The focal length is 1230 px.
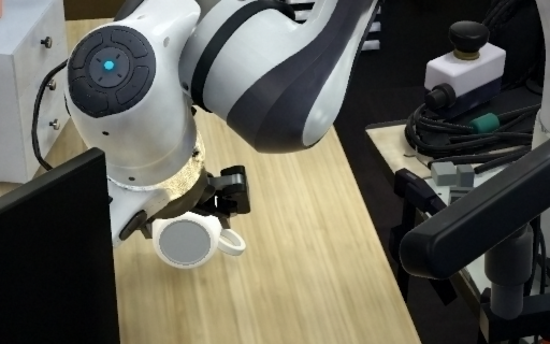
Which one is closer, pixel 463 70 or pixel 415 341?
pixel 415 341

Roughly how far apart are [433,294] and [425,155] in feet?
3.592

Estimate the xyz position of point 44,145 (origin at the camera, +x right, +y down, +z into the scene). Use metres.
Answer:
(-0.265, -0.030, 1.412)

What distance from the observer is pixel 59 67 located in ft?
3.560

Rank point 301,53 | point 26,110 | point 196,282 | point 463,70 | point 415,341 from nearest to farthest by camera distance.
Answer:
point 301,53, point 415,341, point 196,282, point 26,110, point 463,70

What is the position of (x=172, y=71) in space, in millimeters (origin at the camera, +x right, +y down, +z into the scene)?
(-77, -75, 924)

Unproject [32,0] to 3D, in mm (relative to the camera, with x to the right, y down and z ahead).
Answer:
(-276, -195, 1400)

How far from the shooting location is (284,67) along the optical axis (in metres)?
0.912

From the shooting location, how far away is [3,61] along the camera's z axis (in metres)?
1.291

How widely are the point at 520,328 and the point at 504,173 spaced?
0.119 m

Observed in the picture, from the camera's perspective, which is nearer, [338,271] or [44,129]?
[338,271]

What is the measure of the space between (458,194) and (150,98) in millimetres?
656

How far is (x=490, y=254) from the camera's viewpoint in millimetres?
828

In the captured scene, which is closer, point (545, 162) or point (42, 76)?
point (545, 162)

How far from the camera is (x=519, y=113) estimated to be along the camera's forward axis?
169.2cm

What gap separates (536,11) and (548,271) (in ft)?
1.745

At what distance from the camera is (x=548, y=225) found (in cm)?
133.4

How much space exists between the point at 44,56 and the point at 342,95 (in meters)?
0.538

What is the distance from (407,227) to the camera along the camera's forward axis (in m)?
1.483

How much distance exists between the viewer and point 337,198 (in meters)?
1.353

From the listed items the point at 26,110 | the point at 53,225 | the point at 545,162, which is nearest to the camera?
the point at 53,225

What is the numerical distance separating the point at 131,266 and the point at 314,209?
0.215 metres

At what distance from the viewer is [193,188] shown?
42.11 inches
